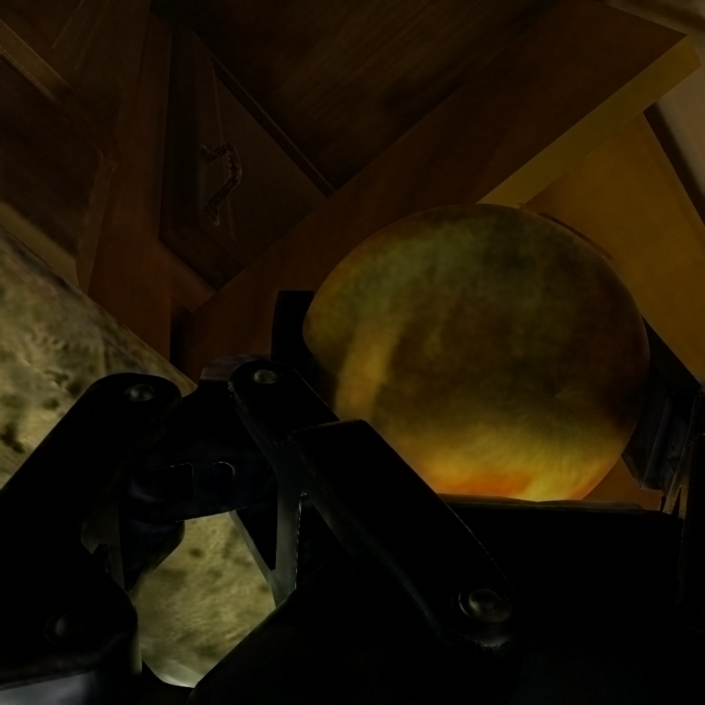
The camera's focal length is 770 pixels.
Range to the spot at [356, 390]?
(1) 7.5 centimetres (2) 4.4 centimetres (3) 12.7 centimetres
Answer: 3
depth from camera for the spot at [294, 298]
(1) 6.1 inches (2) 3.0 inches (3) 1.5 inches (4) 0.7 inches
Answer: 1
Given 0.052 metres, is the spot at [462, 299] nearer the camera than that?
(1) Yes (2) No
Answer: 2
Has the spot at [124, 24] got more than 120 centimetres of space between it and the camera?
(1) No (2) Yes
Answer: 1
